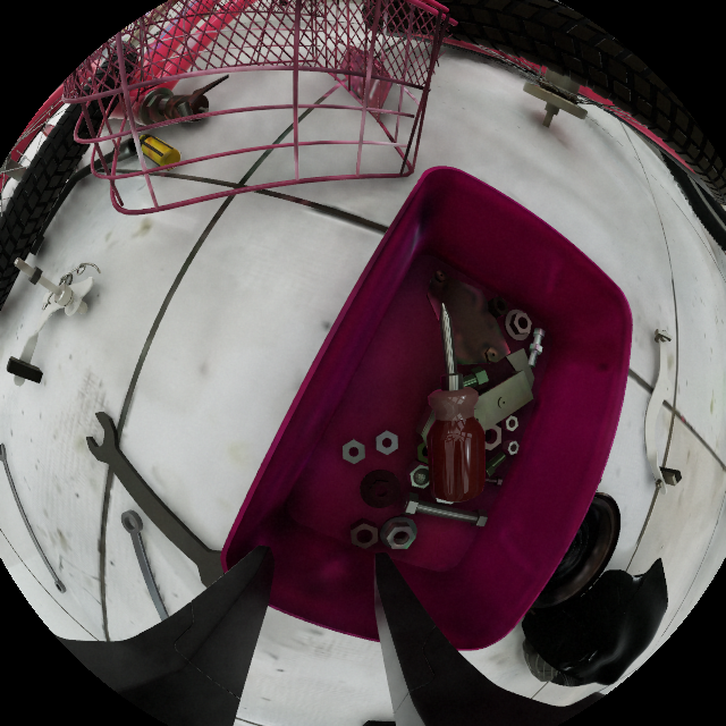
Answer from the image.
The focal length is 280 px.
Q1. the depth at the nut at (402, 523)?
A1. 0.143 metres

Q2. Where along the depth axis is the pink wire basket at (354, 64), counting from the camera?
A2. 0.171 metres

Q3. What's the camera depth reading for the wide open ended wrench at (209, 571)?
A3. 0.129 metres

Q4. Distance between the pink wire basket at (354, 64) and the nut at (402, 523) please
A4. 0.394 metres

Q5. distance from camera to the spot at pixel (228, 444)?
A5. 0.148 metres

